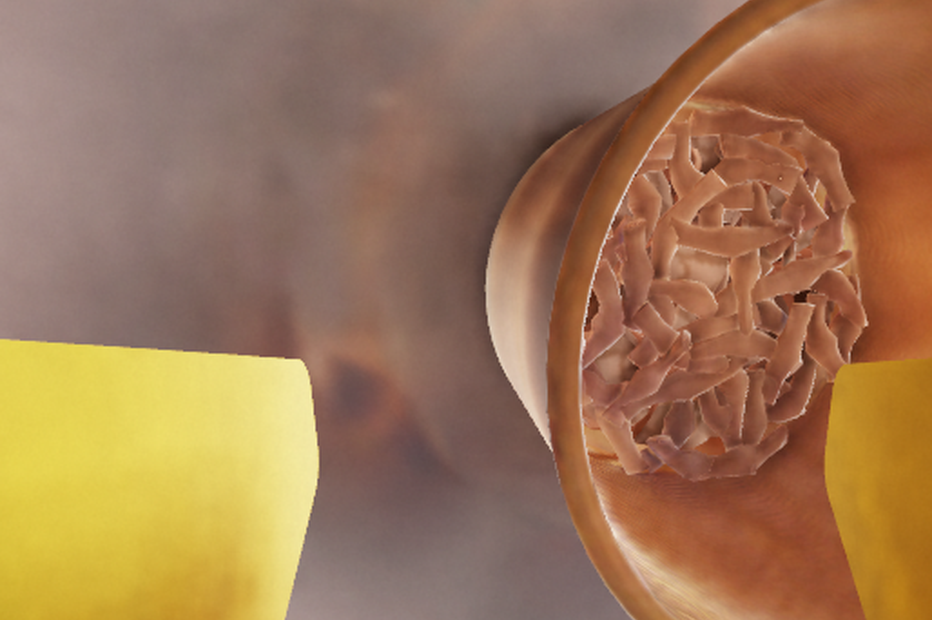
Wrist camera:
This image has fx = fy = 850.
Q: Can you tell me the distance from the gripper's fingers to the reddish-brown strips at (773, 338), in mm?
A: approximately 377 mm
Q: Give the lateral move that would center the gripper on point (802, 323). Report lengths in mm.
A: 128 mm to the right
Q: Vertical misalignment, gripper frame, to point (816, 51): how much and which way, in mm?
A: 45 mm up
